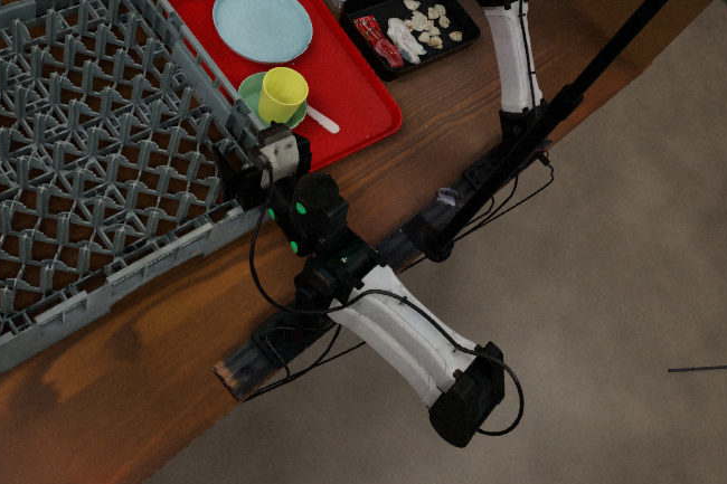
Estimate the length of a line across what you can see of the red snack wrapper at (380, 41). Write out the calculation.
Physical size ≈ 12.8 cm
Edges: (362, 17), (398, 66)
Apparent size = sqrt((398 - 362)^2 + (66 - 17)^2) = 61 px
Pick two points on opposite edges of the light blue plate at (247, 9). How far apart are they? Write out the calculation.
Physical size ≈ 18.4 cm
Edges: (213, 7), (310, 39)
Apparent size = sqrt((310 - 213)^2 + (39 - 7)^2) = 102 px
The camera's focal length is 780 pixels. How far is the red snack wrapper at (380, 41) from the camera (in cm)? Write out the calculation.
Distance = focal length * physical size / apparent size = 780 * 12.8 / 61 = 163.7 cm
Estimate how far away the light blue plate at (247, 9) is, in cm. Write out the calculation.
Distance = focal length * physical size / apparent size = 780 * 18.4 / 102 = 140.7 cm
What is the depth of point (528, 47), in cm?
135.7
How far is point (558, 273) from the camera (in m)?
2.436
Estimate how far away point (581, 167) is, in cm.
270.5
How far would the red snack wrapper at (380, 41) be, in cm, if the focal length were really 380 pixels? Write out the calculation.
Distance = focal length * physical size / apparent size = 380 * 12.8 / 61 = 79.7 cm
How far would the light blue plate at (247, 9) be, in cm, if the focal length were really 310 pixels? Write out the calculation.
Distance = focal length * physical size / apparent size = 310 * 18.4 / 102 = 55.9 cm
